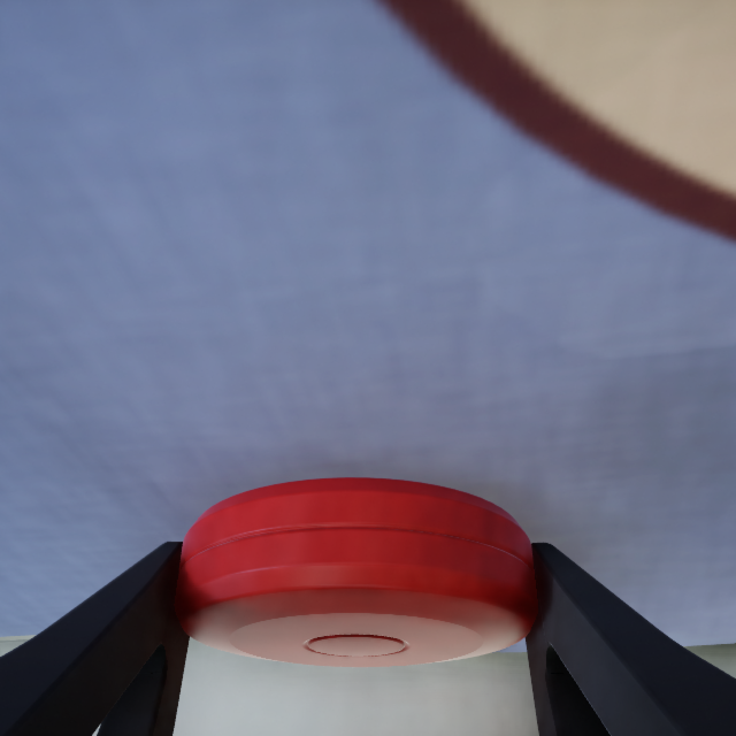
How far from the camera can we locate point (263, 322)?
0.250ft

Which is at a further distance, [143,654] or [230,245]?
[143,654]

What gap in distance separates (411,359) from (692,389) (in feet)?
0.109

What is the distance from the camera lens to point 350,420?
0.295 ft

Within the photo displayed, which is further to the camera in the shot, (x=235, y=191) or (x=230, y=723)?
(x=230, y=723)

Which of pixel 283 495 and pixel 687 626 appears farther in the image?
pixel 687 626

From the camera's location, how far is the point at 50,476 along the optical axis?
0.103m

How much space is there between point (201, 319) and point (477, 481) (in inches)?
1.79

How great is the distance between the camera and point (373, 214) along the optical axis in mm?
65

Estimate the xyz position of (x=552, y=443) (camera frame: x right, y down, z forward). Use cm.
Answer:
(2.4, 1.0, 9.4)

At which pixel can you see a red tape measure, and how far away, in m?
[373,591], 0.086 m

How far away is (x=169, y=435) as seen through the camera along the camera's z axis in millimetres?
94

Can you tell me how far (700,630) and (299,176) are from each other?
113 millimetres

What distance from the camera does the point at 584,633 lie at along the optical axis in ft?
0.271

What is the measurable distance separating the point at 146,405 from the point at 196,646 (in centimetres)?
8.7

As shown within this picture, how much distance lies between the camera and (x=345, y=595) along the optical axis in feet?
0.284

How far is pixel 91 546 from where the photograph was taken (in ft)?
0.397

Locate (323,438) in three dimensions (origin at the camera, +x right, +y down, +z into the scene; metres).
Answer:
(-0.006, 0.009, 0.093)
